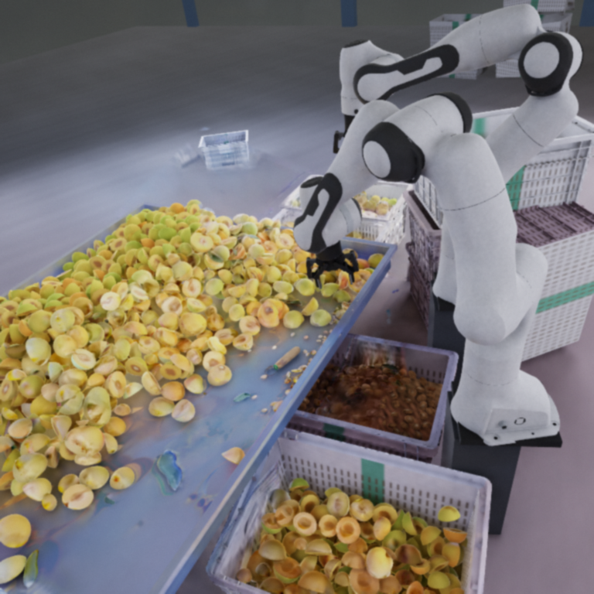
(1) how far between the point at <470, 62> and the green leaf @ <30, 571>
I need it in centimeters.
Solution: 140.4 cm
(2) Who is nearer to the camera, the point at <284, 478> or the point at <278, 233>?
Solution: The point at <284, 478>
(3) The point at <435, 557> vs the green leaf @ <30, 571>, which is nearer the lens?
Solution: The green leaf @ <30, 571>
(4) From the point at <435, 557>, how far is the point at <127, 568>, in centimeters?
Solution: 64.9 cm
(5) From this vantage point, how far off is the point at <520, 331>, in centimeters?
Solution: 99.6 cm
